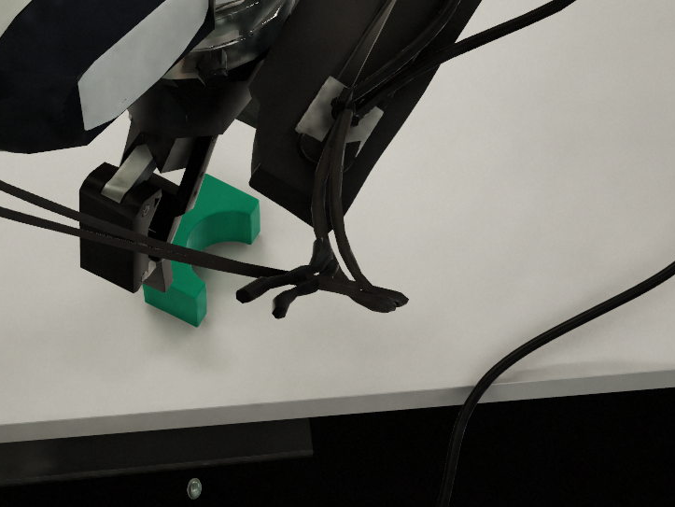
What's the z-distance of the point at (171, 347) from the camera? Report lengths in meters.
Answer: 1.164
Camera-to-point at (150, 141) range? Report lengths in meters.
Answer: 1.019
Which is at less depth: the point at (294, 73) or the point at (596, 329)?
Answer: point at (294, 73)
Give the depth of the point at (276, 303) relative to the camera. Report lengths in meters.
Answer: 0.822
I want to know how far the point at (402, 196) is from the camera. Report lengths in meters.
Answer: 1.206
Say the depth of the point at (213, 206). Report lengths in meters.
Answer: 1.164
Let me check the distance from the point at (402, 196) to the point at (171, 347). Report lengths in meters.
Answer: 0.136
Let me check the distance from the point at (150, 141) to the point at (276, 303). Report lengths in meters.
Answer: 0.214
